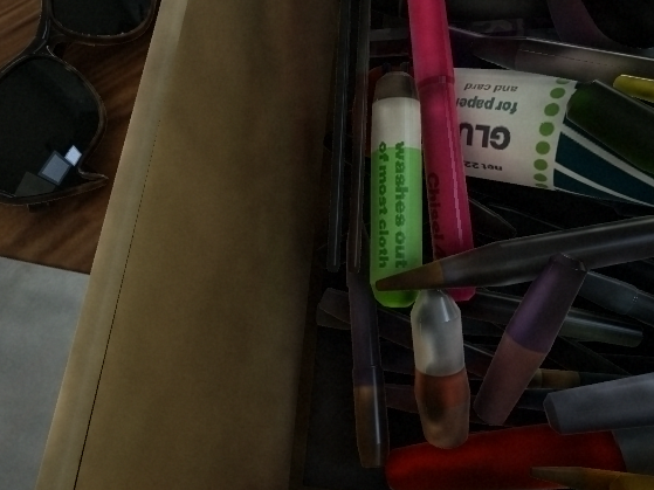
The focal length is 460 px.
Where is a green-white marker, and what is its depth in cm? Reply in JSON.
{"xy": [393, 167], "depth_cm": 10.1}
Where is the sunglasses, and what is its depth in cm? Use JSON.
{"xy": [19, 161], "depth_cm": 16.5}
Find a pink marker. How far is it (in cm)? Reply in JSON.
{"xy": [440, 95], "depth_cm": 10.5}
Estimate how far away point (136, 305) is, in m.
0.05
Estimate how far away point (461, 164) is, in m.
0.10
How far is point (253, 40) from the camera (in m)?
0.09
